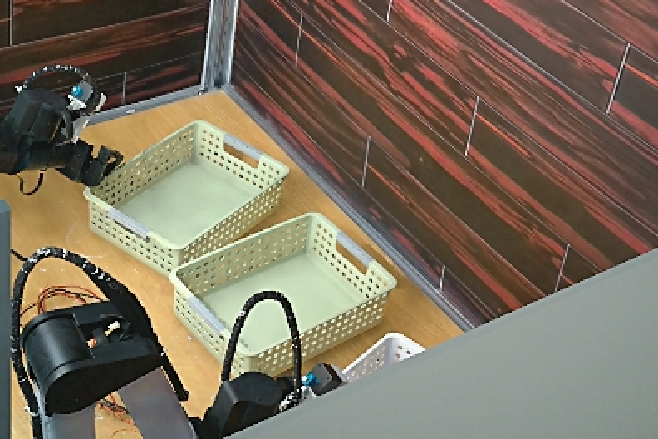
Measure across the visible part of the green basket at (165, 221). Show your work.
Real span ~ 30.3 cm
Edge pixels: (111, 243), (261, 151)
Span in pixels = sqrt((261 - 111)**2 + (243 - 151)**2) = 176 px
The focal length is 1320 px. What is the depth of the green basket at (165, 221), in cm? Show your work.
Distance from the camera = focal length * real span / span in pixels = 1320 * 30.3 / 176 = 227.2 cm
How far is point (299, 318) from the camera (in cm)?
203.8
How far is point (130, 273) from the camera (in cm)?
207.4
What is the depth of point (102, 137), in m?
2.348
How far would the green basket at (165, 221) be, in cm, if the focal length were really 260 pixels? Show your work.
Distance from the camera = focal length * real span / span in pixels = 260 * 30.3 / 176 = 44.8 cm
